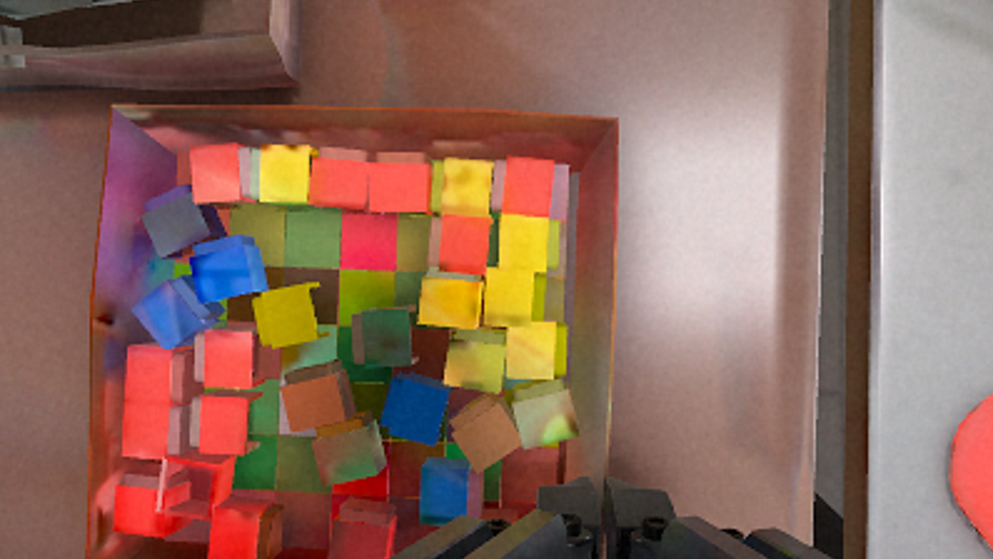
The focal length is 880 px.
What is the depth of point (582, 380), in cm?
24.4
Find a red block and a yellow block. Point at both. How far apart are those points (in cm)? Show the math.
Red block: at (333, 175), depth ≈ 22.9 cm
Yellow block: at (535, 243), depth ≈ 22.7 cm
Difference in the image plane ≈ 5.6 cm
Depth difference = 22.9 − 22.7 = 0.2 cm
Distance = √(difference in the image plane² + depth difference²) = √(5.6² + 0.2²) = 5.6 cm
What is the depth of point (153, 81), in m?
0.243
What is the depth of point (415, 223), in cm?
24.0
